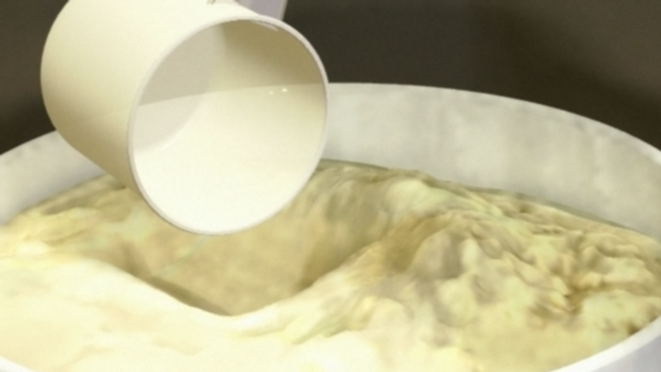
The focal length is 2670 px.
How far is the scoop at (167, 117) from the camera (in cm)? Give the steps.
True size ≈ 6.1 cm
Edge pixels: (49, 117), (330, 117)
Size in the image = 330 - 49 = 281 px
Depth = focal length × true size / size in the image = 2670 × 6.1 / 281 = 58.0 cm
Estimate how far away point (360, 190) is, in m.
0.572
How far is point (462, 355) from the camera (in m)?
0.511
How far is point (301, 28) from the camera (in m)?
0.851
